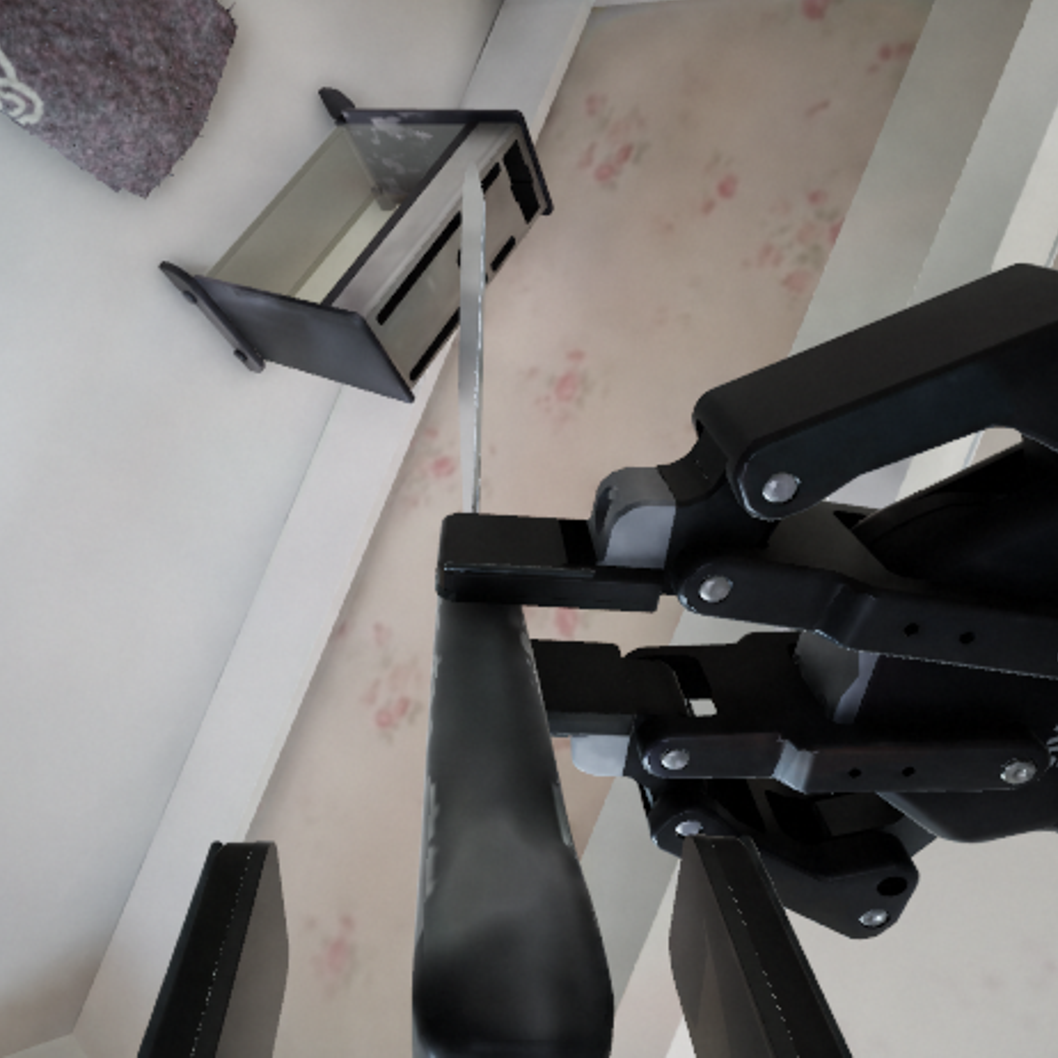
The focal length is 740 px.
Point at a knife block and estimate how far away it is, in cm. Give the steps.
Location: (351, 216)
Opposite edges: (251, 370), (491, 109)
Apparent size = √((491 − 251)² + (370 − 109)²) = 355 px
Actual size ≈ 28.1 cm
Distance from the camera = focal length × actual size / apparent size = 740 × 28.1 / 355 = 58.6 cm
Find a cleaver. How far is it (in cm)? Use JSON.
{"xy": [553, 992], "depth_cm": 6.1}
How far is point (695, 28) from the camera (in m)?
0.68
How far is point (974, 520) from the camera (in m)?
0.12
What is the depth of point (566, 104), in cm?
74.2
